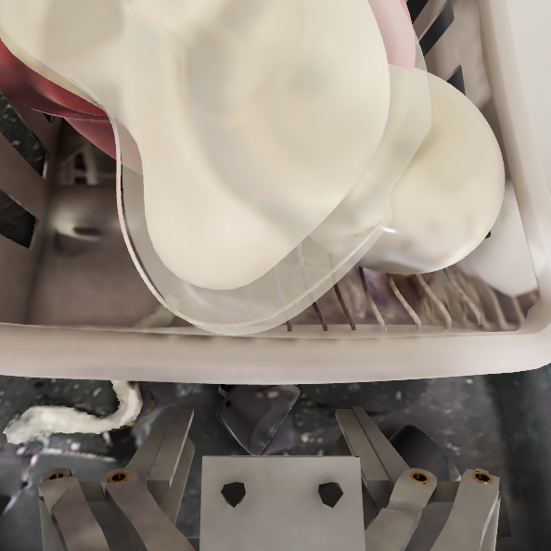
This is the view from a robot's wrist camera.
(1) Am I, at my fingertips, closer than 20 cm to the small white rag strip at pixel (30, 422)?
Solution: Yep
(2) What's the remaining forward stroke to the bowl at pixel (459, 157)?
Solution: 1.4 cm from the fingertips.
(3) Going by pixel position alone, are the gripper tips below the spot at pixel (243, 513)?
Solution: Nope.
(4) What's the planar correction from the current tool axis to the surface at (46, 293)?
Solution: You'd move 12.0 cm left and 5.7 cm up.
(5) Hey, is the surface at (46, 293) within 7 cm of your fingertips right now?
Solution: Nope
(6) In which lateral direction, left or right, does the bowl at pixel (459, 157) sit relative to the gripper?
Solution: right
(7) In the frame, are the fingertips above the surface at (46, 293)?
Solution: Nope.
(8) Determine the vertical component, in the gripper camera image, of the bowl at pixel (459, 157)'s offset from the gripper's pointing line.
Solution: It's 12.5 cm up.
